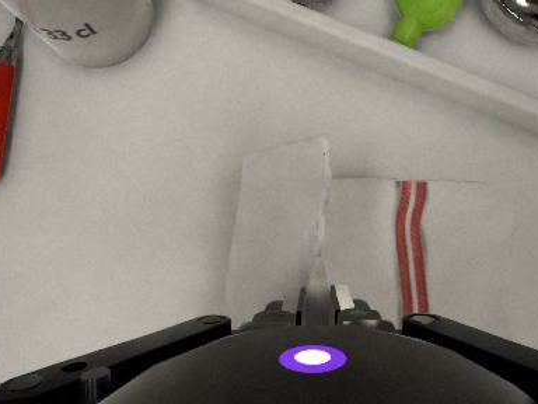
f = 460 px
Prompt: left/right distance from the fingertips to the red handled utensil at (0, 93)
Tell me briefly.
Response: 22.4 centimetres left, roughly.

Prompt: How far is the red handled utensil at (0, 93) from where the picture was taken? Tell me briefly.
Response: Roughly 32.4 centimetres from the viewpoint.

